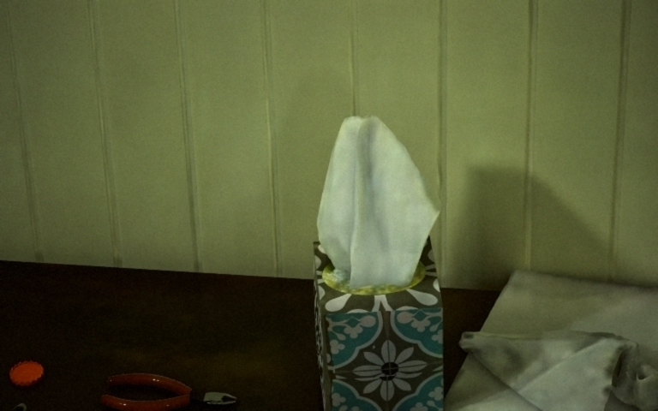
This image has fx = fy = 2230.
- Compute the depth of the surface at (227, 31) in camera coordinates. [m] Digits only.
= 2.12
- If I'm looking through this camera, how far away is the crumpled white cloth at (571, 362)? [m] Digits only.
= 2.07
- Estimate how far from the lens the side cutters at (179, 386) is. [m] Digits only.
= 2.09
